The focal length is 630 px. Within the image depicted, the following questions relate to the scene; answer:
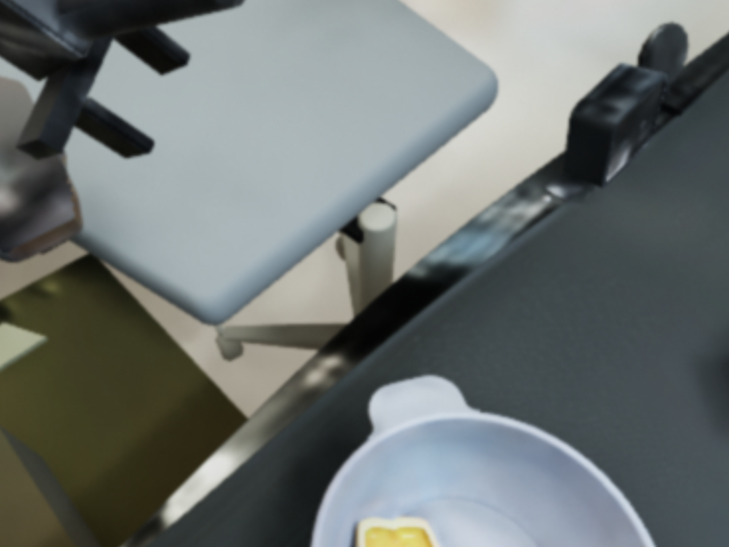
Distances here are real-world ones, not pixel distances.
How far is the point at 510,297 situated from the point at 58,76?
253mm

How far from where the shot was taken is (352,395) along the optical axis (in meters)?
0.32

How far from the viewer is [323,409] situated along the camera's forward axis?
320mm

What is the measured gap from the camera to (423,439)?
0.894 feet

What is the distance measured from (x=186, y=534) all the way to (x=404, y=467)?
107 millimetres

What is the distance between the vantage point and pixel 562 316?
35.3 centimetres

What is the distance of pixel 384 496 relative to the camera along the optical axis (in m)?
0.28

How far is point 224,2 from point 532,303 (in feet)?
0.76

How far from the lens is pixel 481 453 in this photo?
0.28 metres

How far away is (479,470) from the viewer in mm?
286

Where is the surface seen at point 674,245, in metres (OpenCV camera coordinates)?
(0.161, -0.014, 0.379)

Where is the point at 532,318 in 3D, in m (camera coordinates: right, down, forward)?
(0.083, 0.024, 0.352)

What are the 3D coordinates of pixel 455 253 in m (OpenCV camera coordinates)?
(0.047, -0.011, 0.377)

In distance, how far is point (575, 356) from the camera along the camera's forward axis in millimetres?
340

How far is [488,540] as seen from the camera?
28.4cm

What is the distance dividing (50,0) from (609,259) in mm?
305
